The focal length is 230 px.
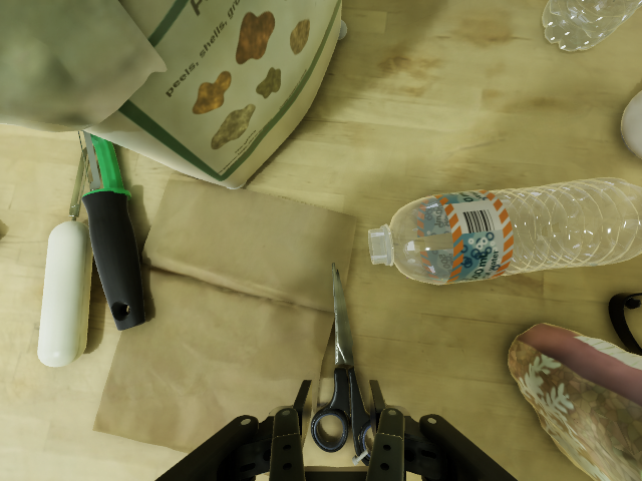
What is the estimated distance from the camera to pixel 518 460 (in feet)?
0.509

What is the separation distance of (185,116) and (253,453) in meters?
0.161

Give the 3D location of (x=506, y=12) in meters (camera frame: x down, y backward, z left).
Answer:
(-0.221, -0.199, -0.182)

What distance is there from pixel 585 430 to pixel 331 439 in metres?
0.159

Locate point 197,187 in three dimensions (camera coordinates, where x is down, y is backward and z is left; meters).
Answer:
(-0.046, -0.214, 0.104)

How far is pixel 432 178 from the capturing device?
189 millimetres

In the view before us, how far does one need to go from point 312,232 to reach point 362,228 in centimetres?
4.3

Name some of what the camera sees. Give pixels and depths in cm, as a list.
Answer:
- black scissors [361, 414]: 17.0 cm

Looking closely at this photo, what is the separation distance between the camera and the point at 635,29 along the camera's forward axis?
0.590 feet

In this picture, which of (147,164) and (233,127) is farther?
(147,164)

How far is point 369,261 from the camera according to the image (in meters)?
0.188

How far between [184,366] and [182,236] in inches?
4.11

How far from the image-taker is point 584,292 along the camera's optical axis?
0.529 feet

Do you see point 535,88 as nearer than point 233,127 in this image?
No

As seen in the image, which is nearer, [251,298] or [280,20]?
[280,20]

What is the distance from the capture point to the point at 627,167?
0.167m

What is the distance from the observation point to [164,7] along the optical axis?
0.269 feet

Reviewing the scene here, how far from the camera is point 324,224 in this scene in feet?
0.639
